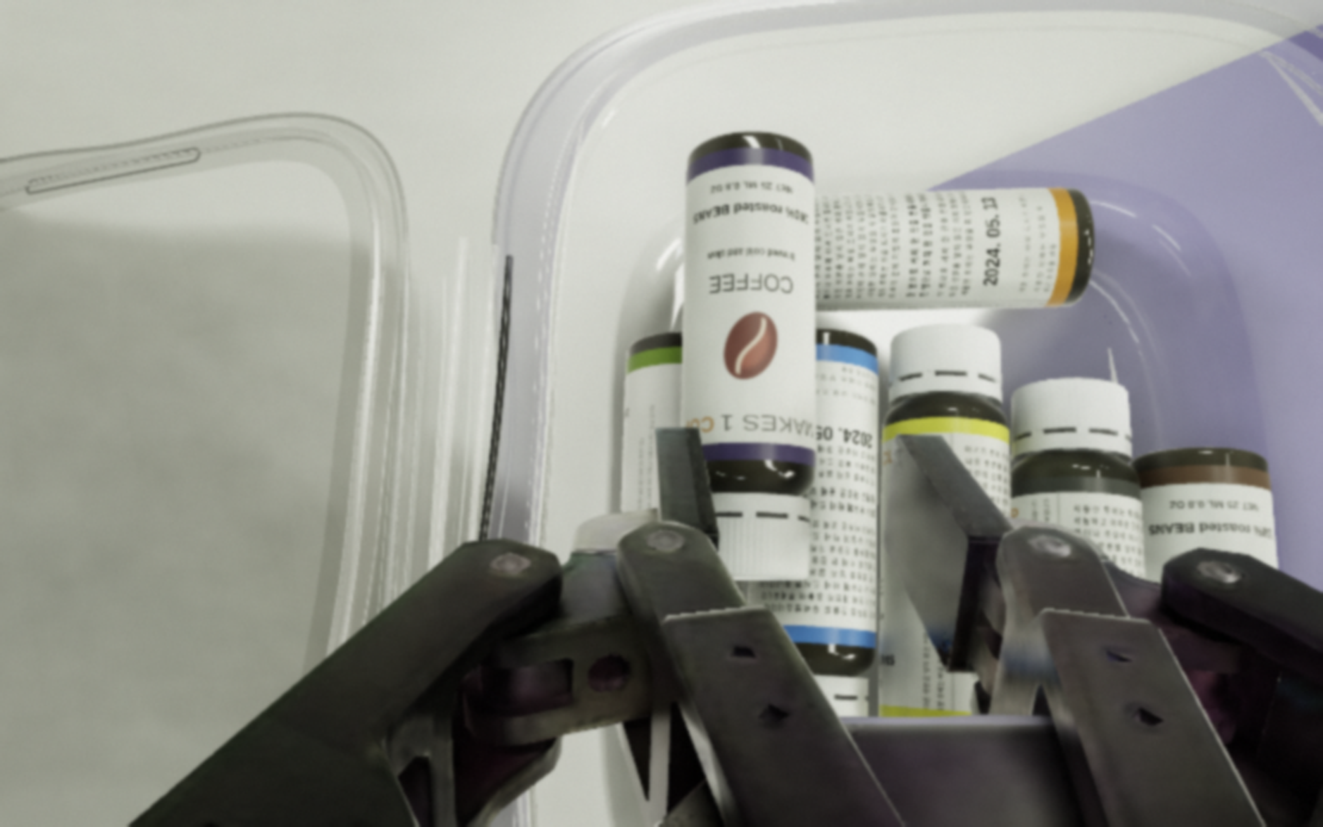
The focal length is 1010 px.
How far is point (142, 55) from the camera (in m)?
0.251
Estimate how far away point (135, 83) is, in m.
0.249
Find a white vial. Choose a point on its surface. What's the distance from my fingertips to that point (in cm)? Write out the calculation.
Where the fingertips would meet: at (792, 485), depth: about 17.1 cm
White vial: at (767, 238), depth: about 17.4 cm
Forward = object depth - fingertip depth = 17.4 - 17.1 = 0.3 cm
Right of the fingertips: about -0.4 cm
Down from the fingertips: about -4.2 cm
Total distance = sqrt(forward^2 + right^2 + down^2) = sqrt(0.3^2 + (-0.4)^2 + (-4.2)^2) = 4.2 cm
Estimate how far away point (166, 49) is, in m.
0.251
